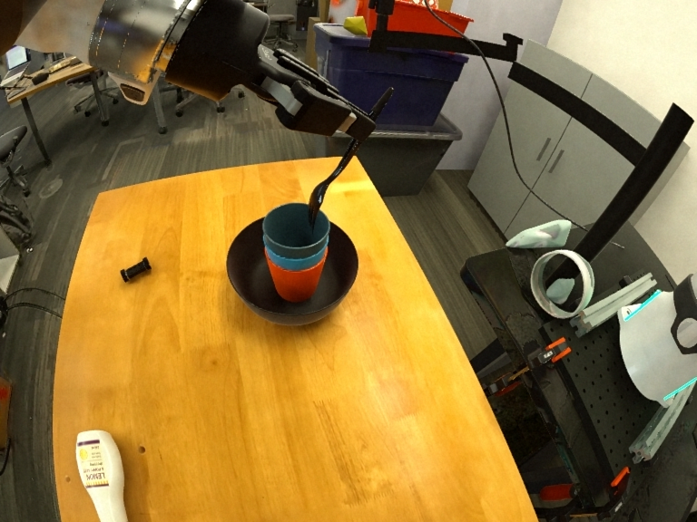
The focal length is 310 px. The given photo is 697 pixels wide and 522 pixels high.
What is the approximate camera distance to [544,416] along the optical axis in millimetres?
311

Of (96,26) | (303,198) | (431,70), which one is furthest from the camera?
(431,70)

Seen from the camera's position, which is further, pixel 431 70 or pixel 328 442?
pixel 431 70

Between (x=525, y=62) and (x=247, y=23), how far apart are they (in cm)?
170.5

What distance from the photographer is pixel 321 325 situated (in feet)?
1.333

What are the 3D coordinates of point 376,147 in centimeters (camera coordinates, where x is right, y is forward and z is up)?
(13.4, 142.8, 55.3)

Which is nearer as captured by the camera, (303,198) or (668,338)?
(668,338)

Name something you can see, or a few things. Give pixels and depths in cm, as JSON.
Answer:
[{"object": "dark blue cup", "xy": [288, 219], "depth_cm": 37.8}, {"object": "black fork", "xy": [348, 154], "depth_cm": 28.0}, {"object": "white bottle", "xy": [94, 448], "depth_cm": 21.6}, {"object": "light blue cup", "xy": [305, 262], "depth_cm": 34.0}, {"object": "orange cup", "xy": [283, 282], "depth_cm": 37.1}]

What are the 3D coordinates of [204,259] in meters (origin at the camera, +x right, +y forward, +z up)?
(-0.224, 0.446, 0.002)

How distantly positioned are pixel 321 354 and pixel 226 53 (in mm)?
341

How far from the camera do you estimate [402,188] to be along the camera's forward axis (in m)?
1.751

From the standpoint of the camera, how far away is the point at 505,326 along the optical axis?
37.3cm

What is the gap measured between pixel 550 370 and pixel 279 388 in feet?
1.161

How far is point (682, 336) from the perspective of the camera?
212mm

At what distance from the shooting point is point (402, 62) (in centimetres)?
112.8

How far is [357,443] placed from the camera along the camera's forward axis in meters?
0.313

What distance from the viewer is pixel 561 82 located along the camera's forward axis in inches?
41.04

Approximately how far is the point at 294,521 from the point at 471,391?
276 millimetres
